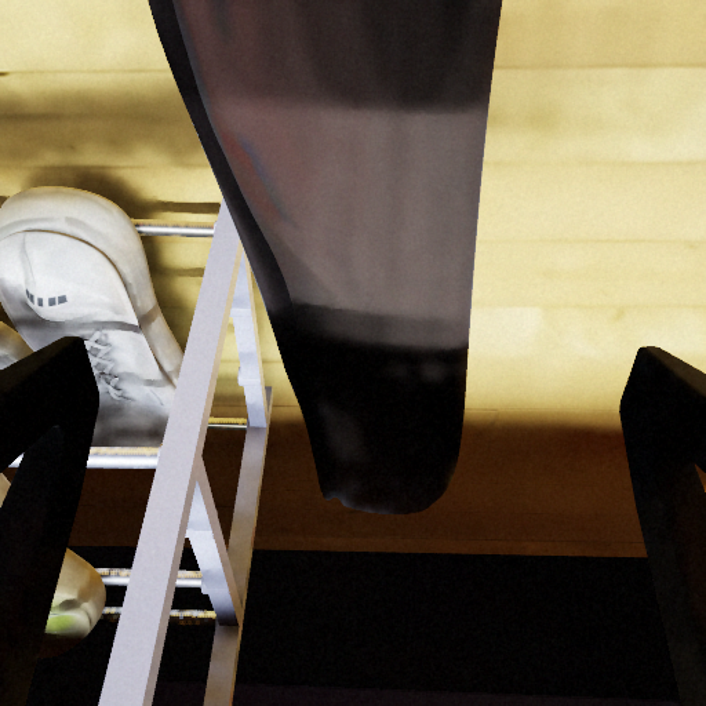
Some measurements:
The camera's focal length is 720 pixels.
Q: Work out how far left or right the grey metal shoe rack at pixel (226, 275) is from the claw.
1: 0.076 meters right 2: 0.076 meters left
A: 2
Q: What about the spot at pixel (668, 213), within 0.5 meters of the jaw tips?
1: Yes 2: No
A: 1
Q: How far forward until the jaws are level with the grey metal shoe rack?
1: 0.100 meters 2: 0.246 meters 3: 0.157 meters
A: 2
Q: If I wanted my jaws lined up with the spot at pixel (122, 338), how far would I slide sideways?
1: 0.153 meters left 2: 0.153 meters right
A: 1
Q: Along the viewing direction, how far away is the spot at pixel (2, 116)?
1: 0.422 meters 2: 0.151 meters 3: 0.300 meters 4: 0.212 meters
A: 1
Q: how far till the fingertips are even with the spot at pixel (122, 338)
1: 0.266 meters 2: 0.392 meters
A: 1
